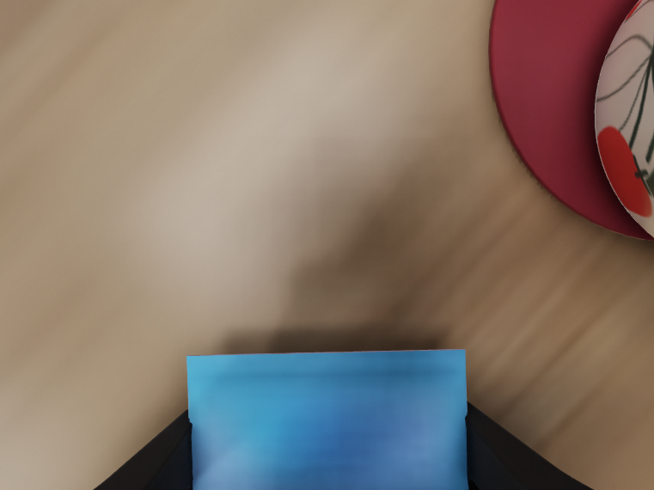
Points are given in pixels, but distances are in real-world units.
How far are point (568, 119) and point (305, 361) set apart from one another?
7.9 centimetres

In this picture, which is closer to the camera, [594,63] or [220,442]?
[220,442]

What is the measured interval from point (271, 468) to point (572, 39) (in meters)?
0.109

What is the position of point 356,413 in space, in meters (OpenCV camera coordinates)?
(0.005, 0.030, 0.100)

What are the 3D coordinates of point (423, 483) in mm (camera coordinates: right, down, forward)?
(17, 41, 98)

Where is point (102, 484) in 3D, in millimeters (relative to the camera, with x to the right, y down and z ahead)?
(-31, 33, 78)

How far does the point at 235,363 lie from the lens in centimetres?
10.6

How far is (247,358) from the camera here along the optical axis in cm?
10.6

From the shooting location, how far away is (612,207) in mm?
127

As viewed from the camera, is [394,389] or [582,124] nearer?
[394,389]

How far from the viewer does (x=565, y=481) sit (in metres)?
0.076

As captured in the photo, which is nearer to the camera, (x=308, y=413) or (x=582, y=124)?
(x=308, y=413)

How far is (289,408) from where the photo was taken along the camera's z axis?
0.332 feet

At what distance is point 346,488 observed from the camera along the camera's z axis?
98 millimetres

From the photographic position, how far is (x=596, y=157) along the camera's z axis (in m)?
0.127

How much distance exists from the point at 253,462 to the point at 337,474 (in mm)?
15

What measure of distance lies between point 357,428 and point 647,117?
0.237 feet

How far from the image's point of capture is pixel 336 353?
0.347ft

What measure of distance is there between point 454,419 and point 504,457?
1.7cm

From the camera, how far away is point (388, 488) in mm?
98
